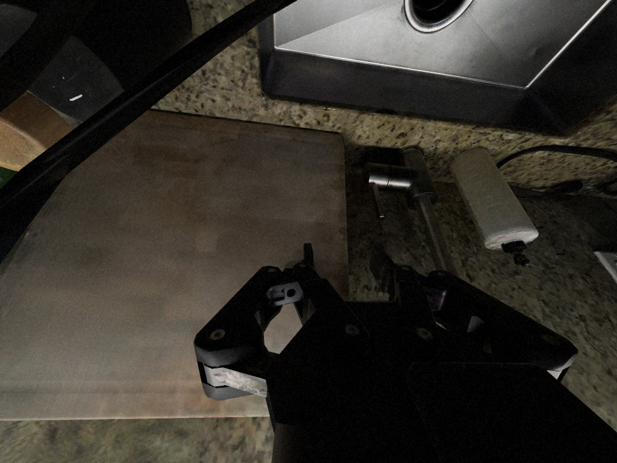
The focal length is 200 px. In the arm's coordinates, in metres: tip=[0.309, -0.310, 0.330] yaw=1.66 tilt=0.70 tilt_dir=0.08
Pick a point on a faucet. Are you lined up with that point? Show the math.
Faucet: at (370, 181)
Where the gripper would land, going straight down: (326, 52)
Gap right in the picture ≈ 0.073 m
Gap up in the picture ≈ -0.085 m
Picture right, in the arm's axes = (cos(yaw), sin(yaw)) = (cos(1.66), sin(1.66)) = (-0.089, 0.996)
Picture up, in the arm's axes = (-sin(yaw), cos(yaw)) = (-0.996, -0.089)
Move = gap right × picture right + gap up × picture up = 0.073 × (-0.089, 0.996) + (-0.085) × (-0.996, -0.089) = (0.078, 0.080) m
Goal = tip + move = (0.309, -0.310) + (0.078, 0.080) = (0.387, -0.230) m
Length of the move = √(0.078² + 0.080²) = 0.112 m
Lined up (within 0.02 m)? 0.112 ≥ 0.02, so no
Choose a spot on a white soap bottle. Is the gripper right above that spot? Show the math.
White soap bottle: at (496, 226)
Where the gripper would land, going straight down: (326, 52)
Gap right in the picture ≈ 0.249 m
Gap up in the picture ≈ -0.089 m
Picture right, in the arm's axes = (cos(yaw), sin(yaw)) = (cos(1.66), sin(1.66)) = (-0.089, 0.996)
Picture up, in the arm's axes = (-sin(yaw), cos(yaw)) = (-0.996, -0.089)
Move = gap right × picture right + gap up × picture up = 0.249 × (-0.089, 0.996) + (-0.089) × (-0.996, -0.089) = (0.066, 0.256) m
Goal = tip + move = (0.309, -0.310) + (0.066, 0.256) = (0.375, -0.054) m
Length of the move = √(0.066² + 0.256²) = 0.264 m
Lined up (within 0.02 m)? 0.264 ≥ 0.02, so no
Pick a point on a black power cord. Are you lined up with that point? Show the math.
Black power cord: at (522, 152)
Where the gripper would land, going straight down: (326, 52)
Gap right in the picture ≈ 0.357 m
Gap up in the picture ≈ -0.077 m
Picture right, in the arm's axes = (cos(yaw), sin(yaw)) = (cos(1.66), sin(1.66)) = (-0.089, 0.996)
Picture up, in the arm's axes = (-sin(yaw), cos(yaw)) = (-0.996, -0.089)
Move = gap right × picture right + gap up × picture up = 0.357 × (-0.089, 0.996) + (-0.077) × (-0.996, -0.089) = (0.045, 0.362) m
Goal = tip + move = (0.309, -0.310) + (0.045, 0.362) = (0.354, 0.052) m
Length of the move = √(0.045² + 0.362²) = 0.365 m
Lined up (within 0.02 m)? 0.365 ≥ 0.02, so no
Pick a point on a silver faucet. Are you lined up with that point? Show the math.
Silver faucet: at (439, 250)
Where the gripper would land, going straight down: (326, 52)
Gap right in the picture ≈ 0.156 m
Gap up in the picture ≈ -0.094 m
Picture right, in the arm's axes = (cos(yaw), sin(yaw)) = (cos(1.66), sin(1.66)) = (-0.089, 0.996)
Picture up, in the arm's axes = (-sin(yaw), cos(yaw)) = (-0.996, -0.089)
Move = gap right × picture right + gap up × picture up = 0.156 × (-0.089, 0.996) + (-0.094) × (-0.996, -0.089) = (0.080, 0.164) m
Goal = tip + move = (0.309, -0.310) + (0.080, 0.164) = (0.389, -0.146) m
Length of the move = √(0.080² + 0.164²) = 0.182 m
Lined up (within 0.02 m)? 0.182 ≥ 0.02, so no
